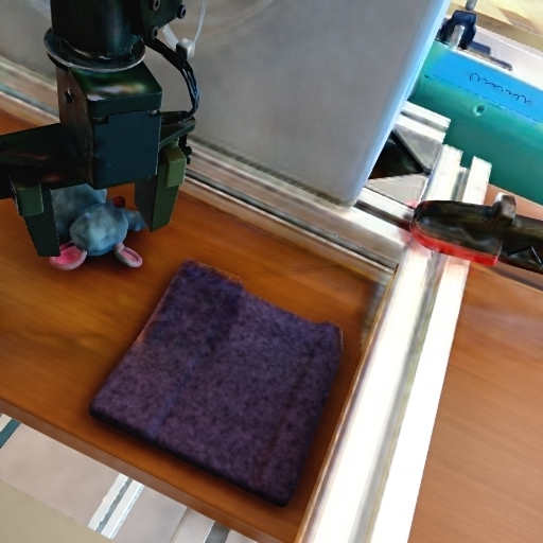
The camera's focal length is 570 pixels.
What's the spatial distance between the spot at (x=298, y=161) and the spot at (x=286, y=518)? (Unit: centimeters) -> 19.4 cm.
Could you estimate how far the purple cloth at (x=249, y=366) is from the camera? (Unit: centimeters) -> 30.0 cm.
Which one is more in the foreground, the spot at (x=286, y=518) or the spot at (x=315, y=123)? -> The spot at (x=286, y=518).
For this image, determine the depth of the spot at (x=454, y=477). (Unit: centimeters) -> 29.4 cm.
